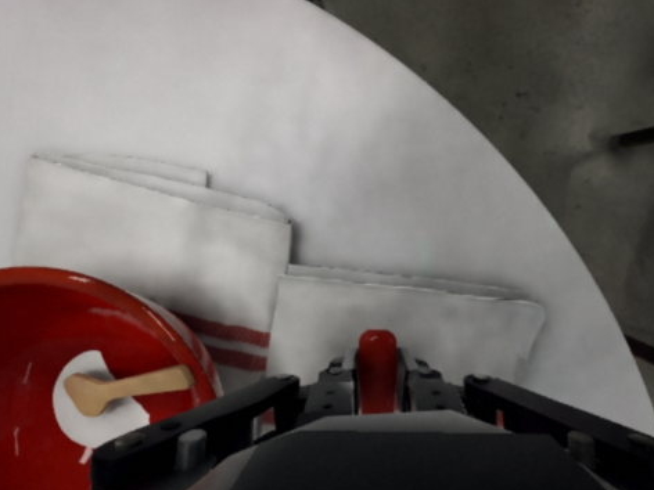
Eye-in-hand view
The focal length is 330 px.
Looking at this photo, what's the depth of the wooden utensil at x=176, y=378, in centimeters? 14.5
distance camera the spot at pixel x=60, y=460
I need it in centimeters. 21.0
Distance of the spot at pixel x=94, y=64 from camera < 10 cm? no
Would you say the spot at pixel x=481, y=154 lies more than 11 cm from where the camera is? yes
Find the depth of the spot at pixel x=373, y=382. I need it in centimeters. 15.0
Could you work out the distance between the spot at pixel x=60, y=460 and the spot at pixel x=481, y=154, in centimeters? 29.2
